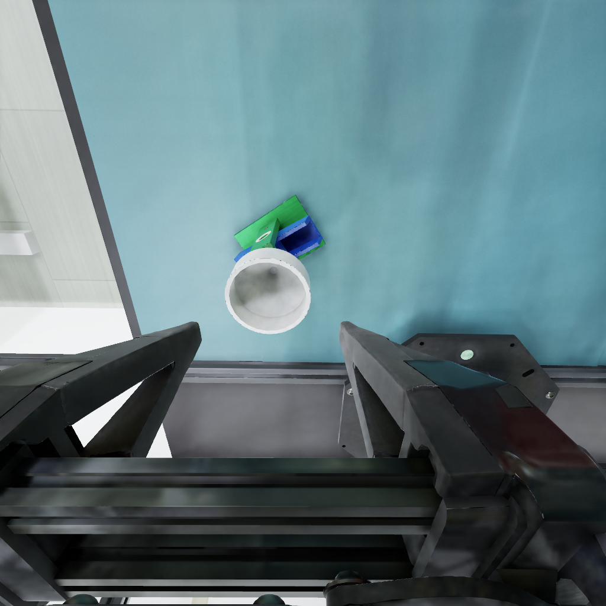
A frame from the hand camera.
**Now determine: the spot at (432, 485) or the spot at (457, 96), which is farther from the camera?**
The spot at (457, 96) is the more distant one.

**how far away is the toy at (281, 241) from the camera in this shot**
The toy at (281, 241) sits about 9.4 inches away.

**Depth difference? the spot at (15, 358) vs. the spot at (539, 99).**
I'd say 4.2 inches.

**How far away from the viewer does the spot at (316, 40) sit?**
Estimated at 7.9 inches.

